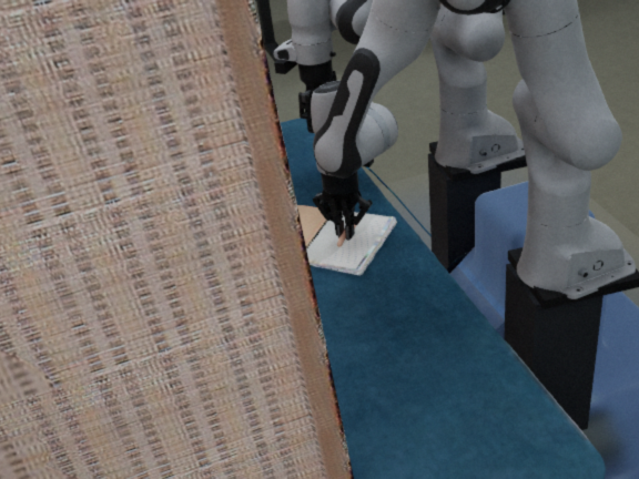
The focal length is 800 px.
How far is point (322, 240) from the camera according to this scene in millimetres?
1769

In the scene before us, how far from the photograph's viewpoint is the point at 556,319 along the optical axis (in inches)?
61.39

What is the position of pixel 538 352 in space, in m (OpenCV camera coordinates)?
(0.438, 0.225, 1.598)

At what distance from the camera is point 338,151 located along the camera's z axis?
142.8cm

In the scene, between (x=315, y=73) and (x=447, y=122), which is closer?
(x=315, y=73)

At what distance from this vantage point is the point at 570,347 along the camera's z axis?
1.61 metres

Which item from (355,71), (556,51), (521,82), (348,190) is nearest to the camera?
(556,51)

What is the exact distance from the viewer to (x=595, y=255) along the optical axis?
4.929ft

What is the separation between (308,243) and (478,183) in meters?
0.48

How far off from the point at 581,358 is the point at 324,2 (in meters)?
0.91

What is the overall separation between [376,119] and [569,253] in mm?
434

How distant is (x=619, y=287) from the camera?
1527mm

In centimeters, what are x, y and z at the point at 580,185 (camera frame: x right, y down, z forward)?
(46.4, -9.6, 142.1)

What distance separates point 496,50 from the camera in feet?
5.63

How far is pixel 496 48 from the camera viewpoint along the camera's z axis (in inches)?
67.40

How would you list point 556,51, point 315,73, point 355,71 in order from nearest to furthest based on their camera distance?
point 556,51 < point 355,71 < point 315,73

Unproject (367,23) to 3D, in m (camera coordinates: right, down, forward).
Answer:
(0.081, -0.362, 1.343)

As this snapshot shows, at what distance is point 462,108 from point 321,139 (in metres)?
0.54

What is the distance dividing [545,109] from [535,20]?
0.15 metres

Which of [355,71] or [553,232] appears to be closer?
[355,71]

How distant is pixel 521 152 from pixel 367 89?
2.406ft

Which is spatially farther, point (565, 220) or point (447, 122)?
point (447, 122)

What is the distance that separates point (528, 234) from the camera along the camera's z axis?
1.52 metres
